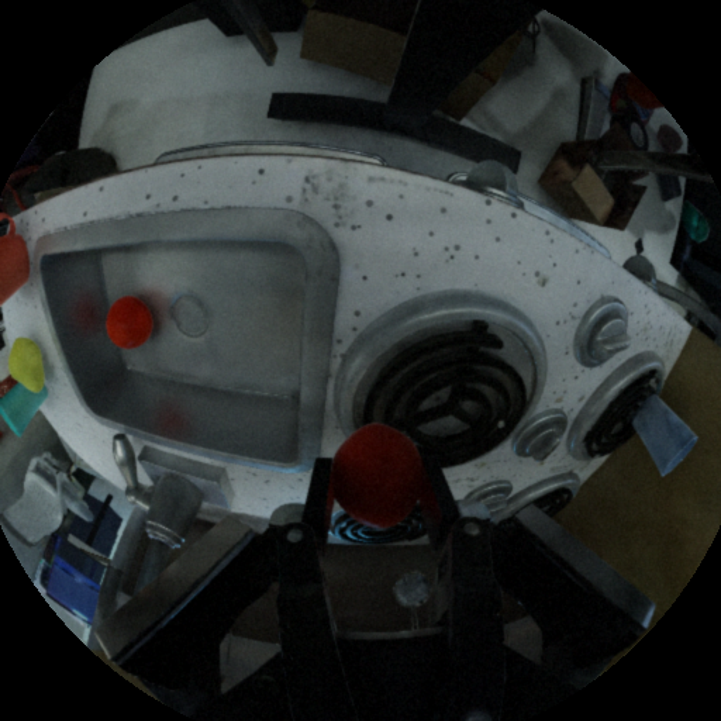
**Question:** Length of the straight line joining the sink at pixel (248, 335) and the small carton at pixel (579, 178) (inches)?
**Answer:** around 28.6 inches

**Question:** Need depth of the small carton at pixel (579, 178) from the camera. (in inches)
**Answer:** around 14.8 inches

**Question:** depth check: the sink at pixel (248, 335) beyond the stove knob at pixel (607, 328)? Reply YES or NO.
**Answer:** YES

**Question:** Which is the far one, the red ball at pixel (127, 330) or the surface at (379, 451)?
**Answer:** the red ball at pixel (127, 330)

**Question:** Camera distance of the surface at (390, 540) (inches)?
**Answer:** around 9.9 inches

